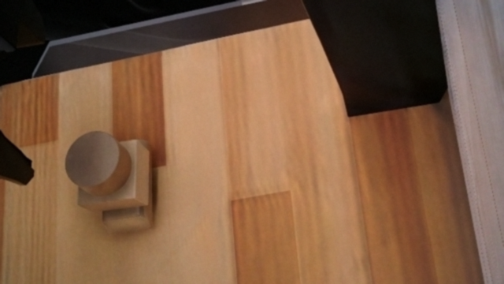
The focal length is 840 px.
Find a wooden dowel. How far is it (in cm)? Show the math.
Position in the image: (94, 154)
Opposite edges: (72, 144), (125, 183)
Apparent size = √((125 − 72)² + (183 − 144)²) = 66 px
Physical size ≈ 3.0 cm
Depth = focal length × physical size / apparent size = 840 × 3.0 / 66 = 38.2 cm
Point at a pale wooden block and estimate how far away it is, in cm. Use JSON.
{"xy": [122, 198], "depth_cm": 38.1}
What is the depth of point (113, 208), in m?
0.397
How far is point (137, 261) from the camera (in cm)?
39.8
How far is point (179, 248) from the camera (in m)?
0.394
